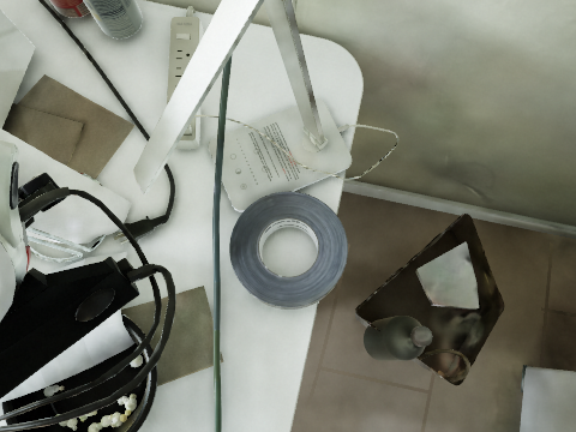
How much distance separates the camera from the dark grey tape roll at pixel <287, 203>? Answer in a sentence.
The dark grey tape roll at pixel <287, 203> appears at a camera distance of 661 mm.
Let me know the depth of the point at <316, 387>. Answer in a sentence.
From the viewpoint of this photo, the point at <316, 387> is 1360 mm away.
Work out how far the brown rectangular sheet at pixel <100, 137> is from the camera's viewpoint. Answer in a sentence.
The image puts the brown rectangular sheet at pixel <100, 137> at a depth of 742 mm.
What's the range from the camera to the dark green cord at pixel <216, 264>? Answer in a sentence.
From the lens, the dark green cord at pixel <216, 264> is about 637 mm away.
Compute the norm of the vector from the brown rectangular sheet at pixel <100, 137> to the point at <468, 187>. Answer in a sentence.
The direct distance between the brown rectangular sheet at pixel <100, 137> and the point at <468, 187> works out to 924 mm.
